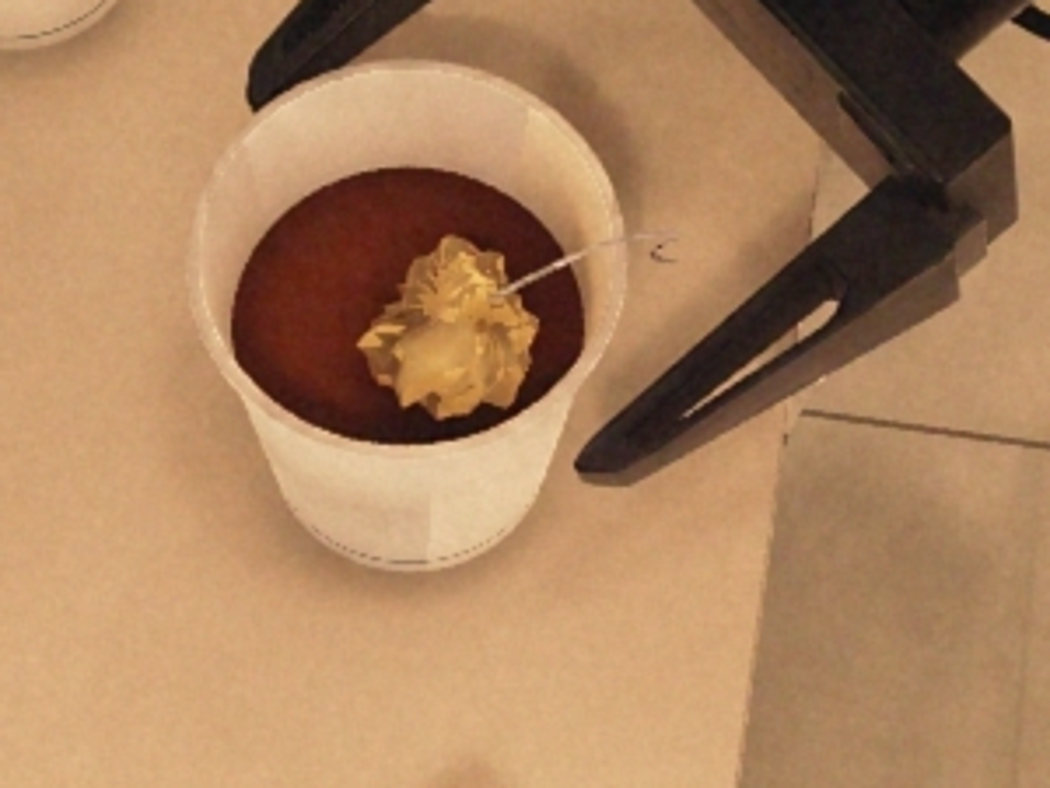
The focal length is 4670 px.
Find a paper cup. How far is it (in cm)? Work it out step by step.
Location: (393, 418)
Endpoints: (280, 489), (518, 87)
Apparent size = sqrt((518 - 280)**2 + (489 - 87)**2) = 467 px
Real size ~ 8.7 cm
Depth = focal length * real size / apparent size = 4670 * 8.7 / 467 = 87.0 cm
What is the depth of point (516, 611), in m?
0.87
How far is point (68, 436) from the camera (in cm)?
89.0
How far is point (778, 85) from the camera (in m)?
0.83
